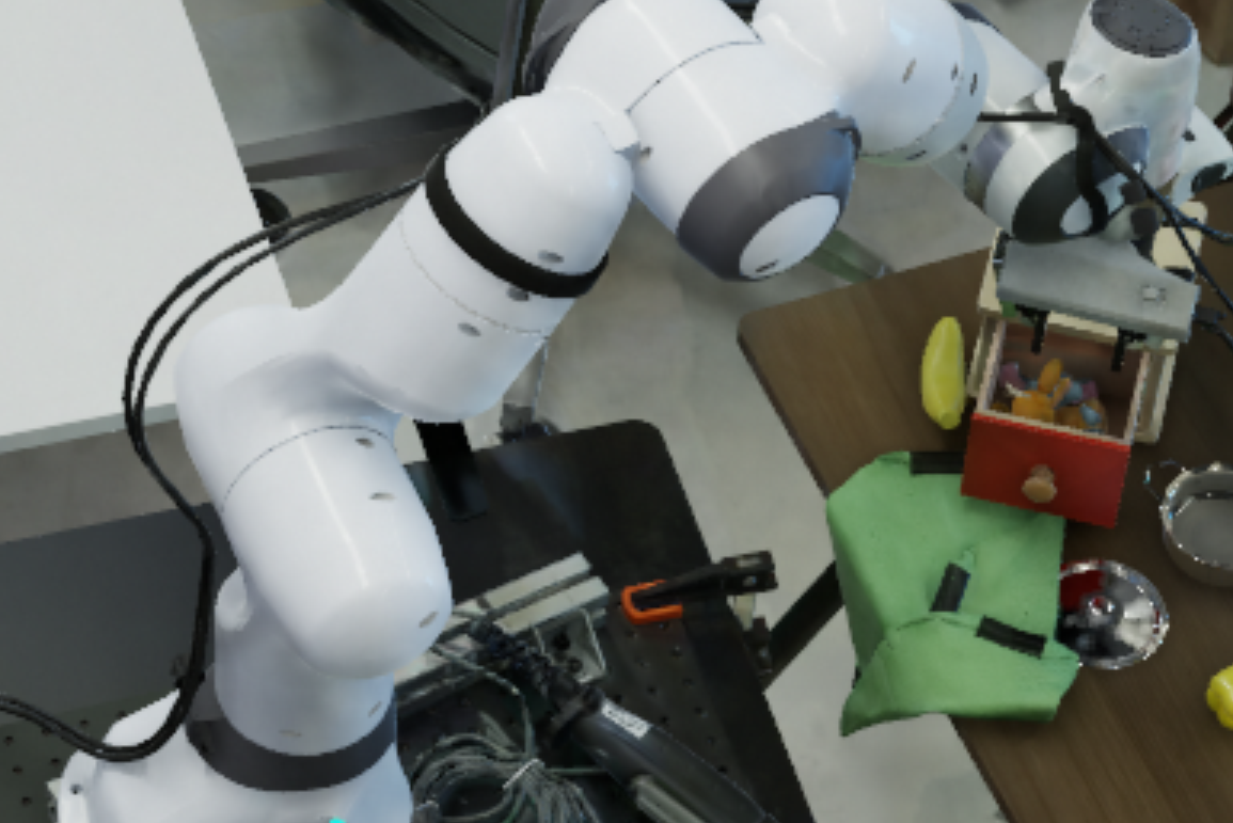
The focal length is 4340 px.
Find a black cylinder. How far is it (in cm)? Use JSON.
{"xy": [626, 757], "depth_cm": 288.7}
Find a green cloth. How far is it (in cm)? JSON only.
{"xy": [975, 597], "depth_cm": 310.9}
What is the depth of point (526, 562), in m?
3.051
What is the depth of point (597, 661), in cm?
297.4
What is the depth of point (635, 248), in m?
4.215
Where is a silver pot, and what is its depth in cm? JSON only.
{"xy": [1231, 526], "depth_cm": 319.2}
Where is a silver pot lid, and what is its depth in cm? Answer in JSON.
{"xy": [1125, 616], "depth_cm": 312.0}
